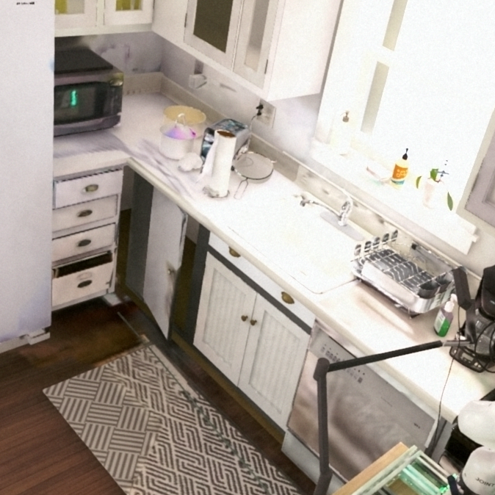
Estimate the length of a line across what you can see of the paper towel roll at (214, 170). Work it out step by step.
Actual size: about 29.5 cm
Edge pixels: (210, 194), (221, 130)
Size in the image = sqrt((221 - 210)^2 + (194 - 130)^2) = 65 px
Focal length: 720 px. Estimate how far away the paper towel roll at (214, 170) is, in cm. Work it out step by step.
Distance = focal length * actual size / size in the image = 720 * 29.5 / 65 = 326.8 cm
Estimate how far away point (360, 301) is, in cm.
281.1
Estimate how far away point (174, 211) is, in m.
3.262
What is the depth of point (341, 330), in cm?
265.4
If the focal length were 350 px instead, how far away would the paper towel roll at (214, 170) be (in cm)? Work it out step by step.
Distance = focal length * actual size / size in the image = 350 * 29.5 / 65 = 158.8 cm
